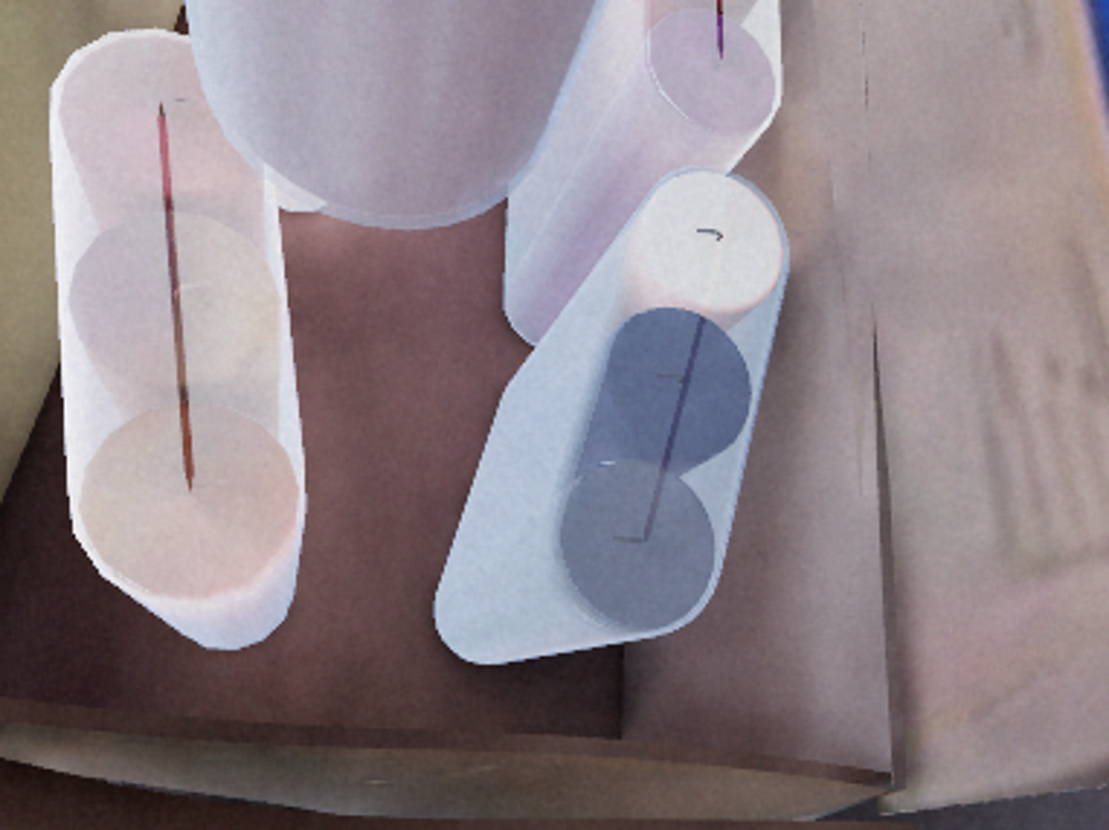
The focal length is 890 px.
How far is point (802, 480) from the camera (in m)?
0.29
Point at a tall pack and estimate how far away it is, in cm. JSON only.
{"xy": [582, 448], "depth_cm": 24.1}
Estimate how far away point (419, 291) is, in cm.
44.5
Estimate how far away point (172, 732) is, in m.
0.16
